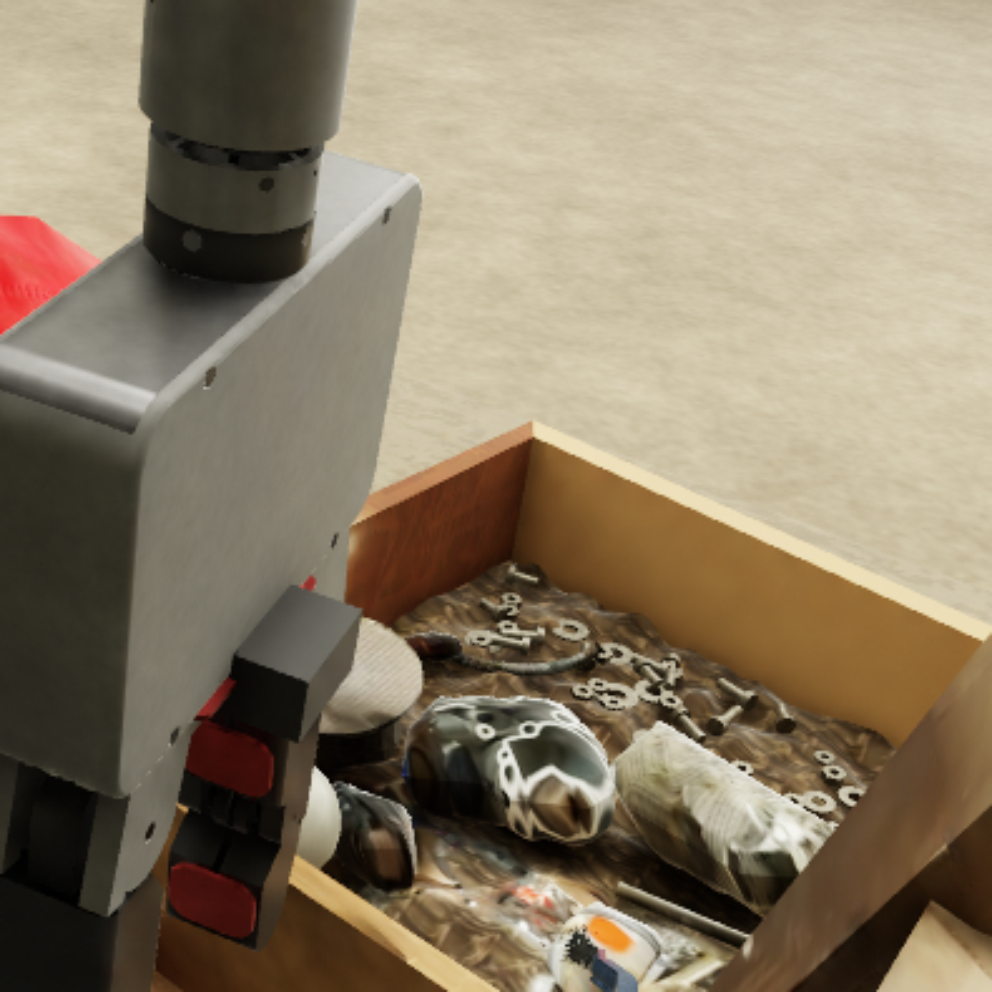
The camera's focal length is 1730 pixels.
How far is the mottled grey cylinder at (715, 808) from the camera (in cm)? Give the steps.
Physical span ~ 5.5 cm
Edges: (679, 868), (738, 771)
Apparent span = sqrt((738 - 679)**2 + (868 - 771)**2) = 114 px
Depth = focal length * physical span / apparent span = 1730 * 5.5 / 114 = 83.5 cm
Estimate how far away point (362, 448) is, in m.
0.529
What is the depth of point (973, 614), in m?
1.115
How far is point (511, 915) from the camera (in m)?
0.793
